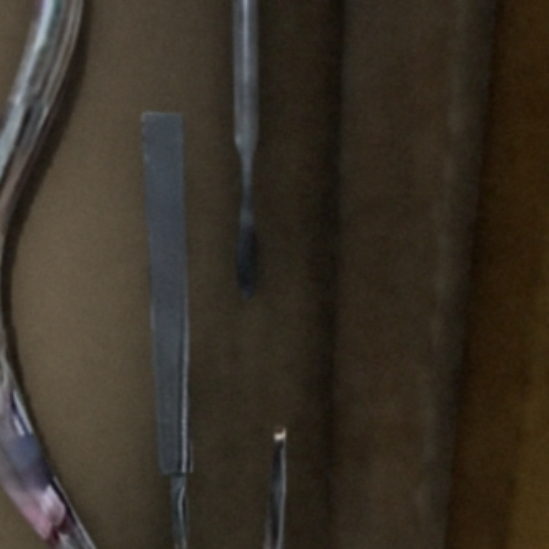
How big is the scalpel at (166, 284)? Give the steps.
Physical span ≈ 11.7 cm
Edges: (162, 113), (174, 545)
Apparent span = √((174 − 162)² + (545 − 113)²) = 432 px
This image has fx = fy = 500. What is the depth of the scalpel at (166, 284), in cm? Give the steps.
Depth = focal length × physical span / apparent span = 500 × 11.7 / 432 = 13.5 cm
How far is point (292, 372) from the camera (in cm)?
14.1
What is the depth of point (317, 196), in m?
0.130
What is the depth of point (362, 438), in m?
0.116
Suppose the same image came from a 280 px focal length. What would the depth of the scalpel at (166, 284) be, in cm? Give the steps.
Depth = focal length × physical span / apparent span = 280 × 11.7 / 432 = 7.6 cm
